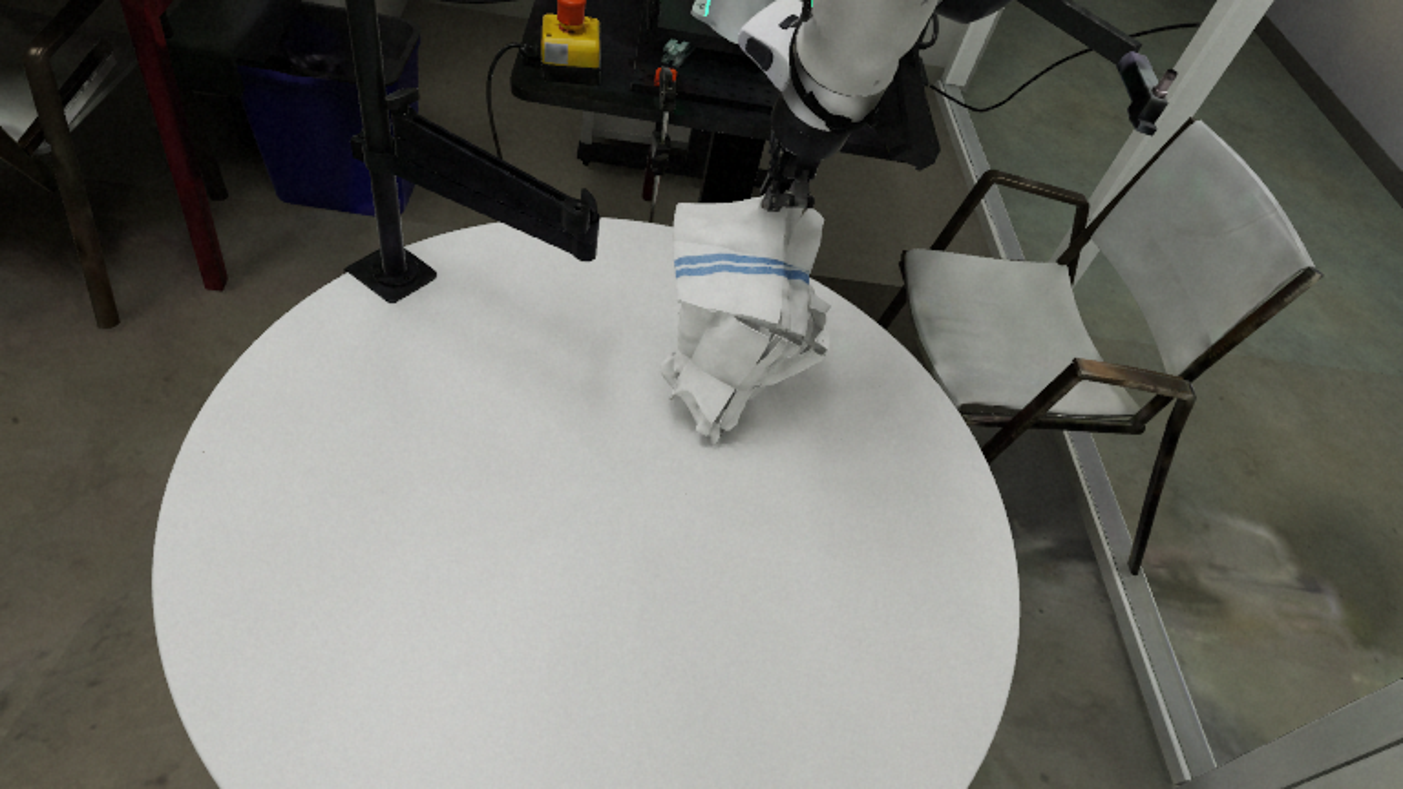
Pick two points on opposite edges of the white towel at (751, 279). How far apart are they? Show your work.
Physical span ≈ 25.4 cm
Opposite edges: (738, 423), (759, 197)
Apparent span = sqrt((759 - 738)^2 + (423 - 197)^2) = 227 px
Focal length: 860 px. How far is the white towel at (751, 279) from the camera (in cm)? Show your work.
Distance = focal length * physical span / apparent span = 860 * 25.4 / 227 = 96.2 cm
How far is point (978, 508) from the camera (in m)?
1.00
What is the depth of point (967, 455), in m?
1.05
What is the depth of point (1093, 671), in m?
1.70
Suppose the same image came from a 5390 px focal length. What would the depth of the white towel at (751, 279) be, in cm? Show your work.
Distance = focal length * physical span / apparent span = 5390 * 25.4 / 227 = 603.1 cm
